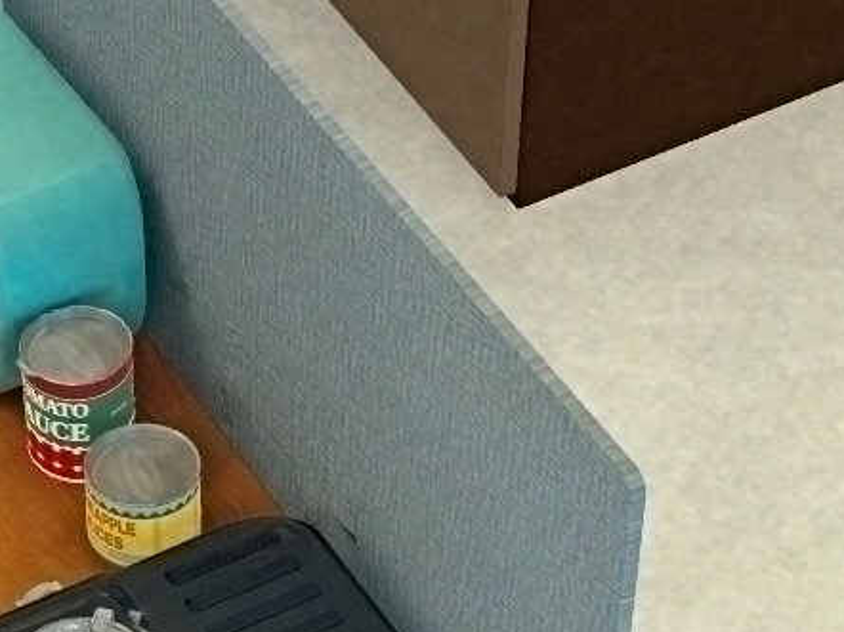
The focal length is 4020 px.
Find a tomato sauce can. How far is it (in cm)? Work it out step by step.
Position in the image: (63, 403)
Edge pixels: (73, 305), (77, 482)
Span in the image = √((77 - 73)² + (482 - 305)²) = 177 px
True span ≈ 10.4 cm
Distance from the camera = focal length × true span / span in the image = 4020 × 10.4 / 177 = 236.2 cm
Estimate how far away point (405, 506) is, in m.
2.209
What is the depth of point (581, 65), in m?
3.417
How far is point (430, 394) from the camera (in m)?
2.117
